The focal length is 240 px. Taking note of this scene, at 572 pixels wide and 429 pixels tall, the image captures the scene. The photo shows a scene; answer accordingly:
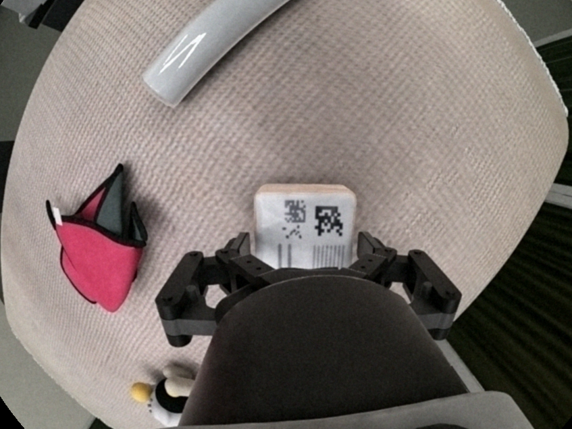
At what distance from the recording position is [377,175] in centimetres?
21.7

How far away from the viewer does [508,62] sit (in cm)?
17.1

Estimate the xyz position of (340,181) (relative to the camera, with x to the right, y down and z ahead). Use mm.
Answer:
(50, -31, 220)

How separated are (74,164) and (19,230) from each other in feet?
0.827

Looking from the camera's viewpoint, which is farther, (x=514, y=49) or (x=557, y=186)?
(x=557, y=186)

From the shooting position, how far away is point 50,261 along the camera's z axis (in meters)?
0.265

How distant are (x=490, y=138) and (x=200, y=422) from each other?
1.069ft

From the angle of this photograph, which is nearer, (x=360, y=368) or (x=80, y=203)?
(x=360, y=368)

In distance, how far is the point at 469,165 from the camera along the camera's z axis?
0.210 m

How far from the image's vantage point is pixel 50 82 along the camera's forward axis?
0.195 metres

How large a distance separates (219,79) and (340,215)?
16.6cm

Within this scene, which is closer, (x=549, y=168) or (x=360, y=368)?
(x=360, y=368)

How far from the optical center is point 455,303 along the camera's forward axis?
8.3 cm

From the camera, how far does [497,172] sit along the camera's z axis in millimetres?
209

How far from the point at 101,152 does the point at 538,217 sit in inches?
31.85

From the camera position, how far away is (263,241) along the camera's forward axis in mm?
187

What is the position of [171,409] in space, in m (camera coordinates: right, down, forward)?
(-0.155, 0.266, 0.229)

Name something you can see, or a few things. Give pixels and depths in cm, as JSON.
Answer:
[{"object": "pink cloth", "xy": [93, 228], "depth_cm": 20.5}]
